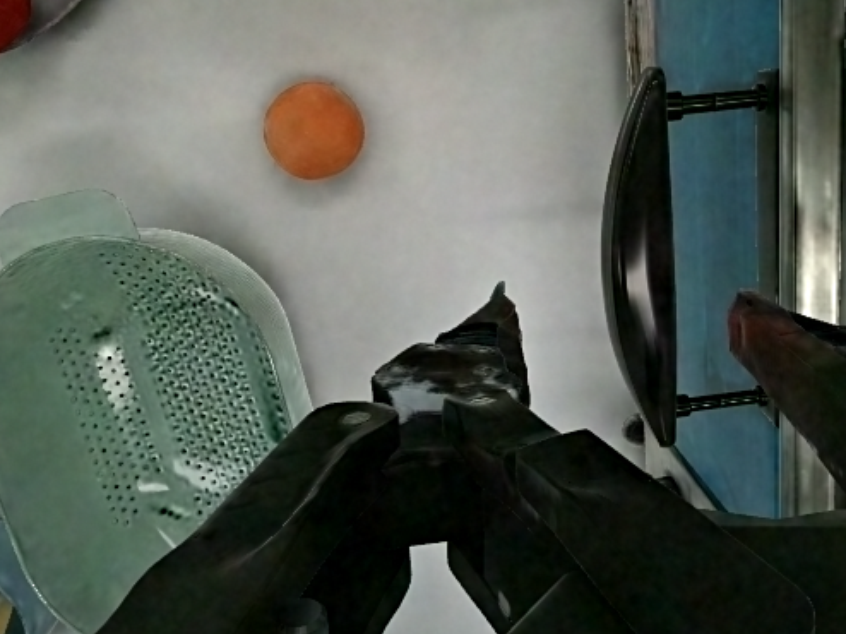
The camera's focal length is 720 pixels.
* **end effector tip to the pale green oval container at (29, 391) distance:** 16 inches
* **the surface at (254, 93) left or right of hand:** Left
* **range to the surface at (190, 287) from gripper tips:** 14 inches
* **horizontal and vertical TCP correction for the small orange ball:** 6 inches to the left; 2 inches up
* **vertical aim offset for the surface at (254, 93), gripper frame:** 2 inches up
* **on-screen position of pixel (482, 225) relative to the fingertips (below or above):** Above
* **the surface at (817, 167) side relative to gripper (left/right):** Right
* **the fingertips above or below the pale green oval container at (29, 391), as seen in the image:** Above
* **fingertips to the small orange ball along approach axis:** 9 inches
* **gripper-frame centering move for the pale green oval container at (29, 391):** 13 inches to the left; 5 inches down
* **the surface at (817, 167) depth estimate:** 10 inches
